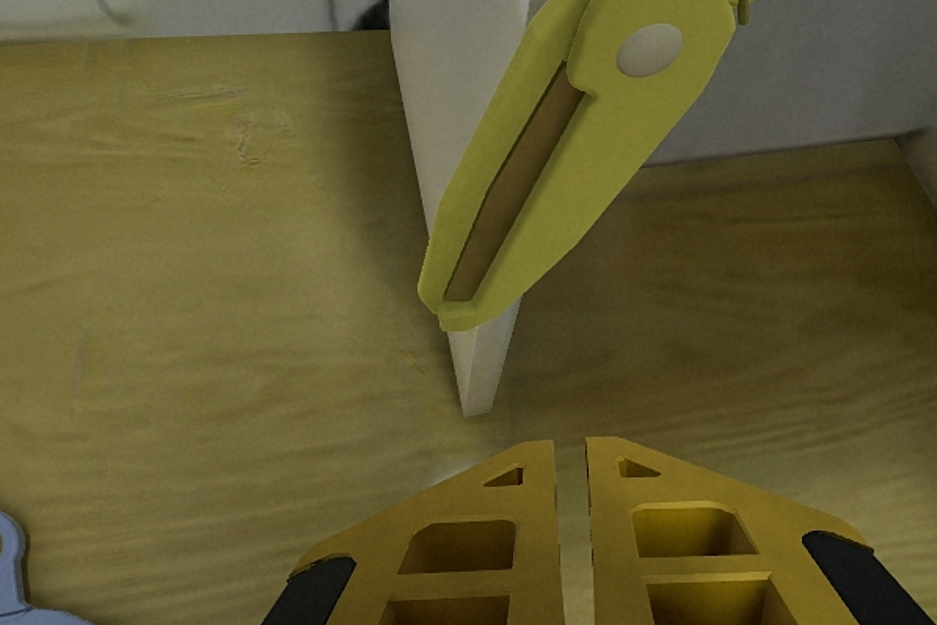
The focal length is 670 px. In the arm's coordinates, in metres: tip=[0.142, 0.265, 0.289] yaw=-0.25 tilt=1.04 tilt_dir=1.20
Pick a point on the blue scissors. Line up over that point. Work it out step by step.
Blue scissors: pixel (8, 619)
Going straight down, the gripper lands at: (477, 576)
Gap right in the picture ≈ -0.170 m
Gap up in the picture ≈ -0.010 m
Picture right, in the arm's axes = (cos(yaw), sin(yaw)) = (cos(-0.25), sin(-0.25)) = (0.969, -0.247)
Picture up, in the arm's axes = (-sin(yaw), cos(yaw)) = (0.247, 0.969)
Move = gap right × picture right + gap up × picture up = -0.170 × (0.969, -0.247) + (-0.010) × (0.247, 0.969) = (-0.167, 0.032) m
Goal = tip + move = (0.142, 0.265) + (-0.167, 0.032) = (-0.025, 0.297) m
Length of the move = √((-0.167)² + 0.032²) = 0.170 m
Lined up before moving (within 0.02 m)? 0.170 ≥ 0.02, so no
